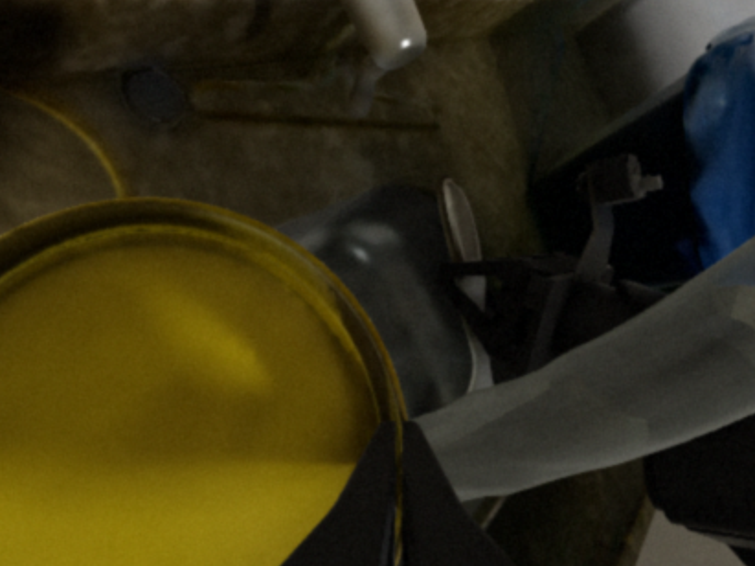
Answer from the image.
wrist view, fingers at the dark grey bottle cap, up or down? up
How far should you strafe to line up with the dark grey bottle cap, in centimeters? 13.7 cm left
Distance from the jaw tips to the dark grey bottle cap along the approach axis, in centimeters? ~22.0 cm
